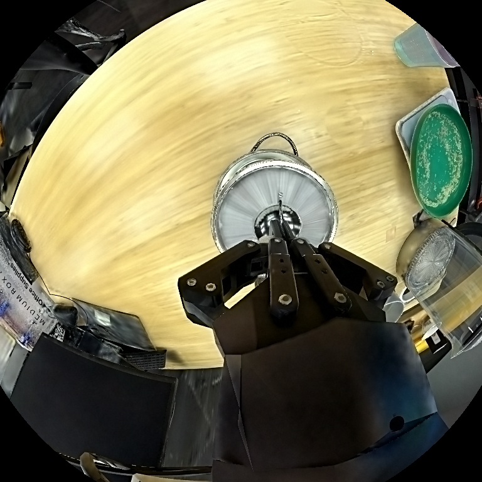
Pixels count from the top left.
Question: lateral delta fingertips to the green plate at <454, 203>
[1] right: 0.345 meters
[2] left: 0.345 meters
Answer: 1

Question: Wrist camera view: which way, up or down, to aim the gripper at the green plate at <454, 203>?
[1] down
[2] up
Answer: 2

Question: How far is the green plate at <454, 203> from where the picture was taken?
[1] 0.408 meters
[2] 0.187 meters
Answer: 2

